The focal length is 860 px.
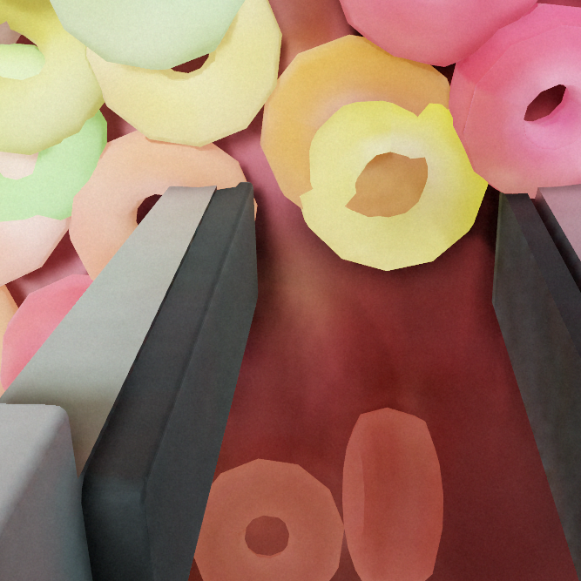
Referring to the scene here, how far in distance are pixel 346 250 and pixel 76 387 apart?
0.037 meters

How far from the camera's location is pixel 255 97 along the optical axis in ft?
0.241

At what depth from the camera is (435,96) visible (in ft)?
0.239

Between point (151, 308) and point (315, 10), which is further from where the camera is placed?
point (315, 10)

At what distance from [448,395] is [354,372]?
0.010 metres

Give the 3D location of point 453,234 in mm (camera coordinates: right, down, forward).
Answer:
(15, -5, 77)

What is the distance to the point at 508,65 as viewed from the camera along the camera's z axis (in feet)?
0.225

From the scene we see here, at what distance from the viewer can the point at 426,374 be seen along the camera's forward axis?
0.306 feet

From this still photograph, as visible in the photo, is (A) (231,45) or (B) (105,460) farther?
(A) (231,45)

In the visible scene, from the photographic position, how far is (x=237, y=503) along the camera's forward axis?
0.306 ft

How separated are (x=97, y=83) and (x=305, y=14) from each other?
2.0cm

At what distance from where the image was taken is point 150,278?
0.060 m

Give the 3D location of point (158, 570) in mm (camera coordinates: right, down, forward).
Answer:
(-7, 14, 44)

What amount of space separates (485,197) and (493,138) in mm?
13

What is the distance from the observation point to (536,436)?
0.063 metres

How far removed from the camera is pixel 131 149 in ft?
0.252
